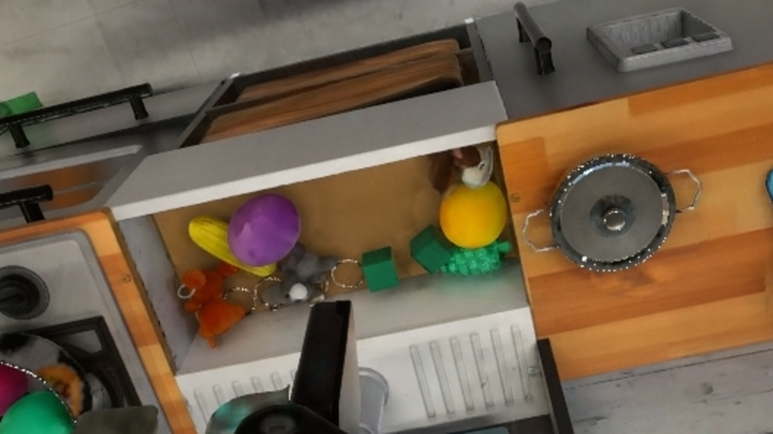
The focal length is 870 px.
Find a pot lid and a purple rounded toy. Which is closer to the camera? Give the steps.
Pot lid: pixel (602, 204), depth: about 68.2 cm
Purple rounded toy: pixel (267, 242), depth: about 76.2 cm
Compare the depths: 68.2 < 76.2
Closer: pot lid
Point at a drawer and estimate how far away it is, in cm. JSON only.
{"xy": [159, 118], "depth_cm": 106.6}
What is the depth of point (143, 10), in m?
1.20
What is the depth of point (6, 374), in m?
0.71
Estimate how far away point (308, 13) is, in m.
1.20
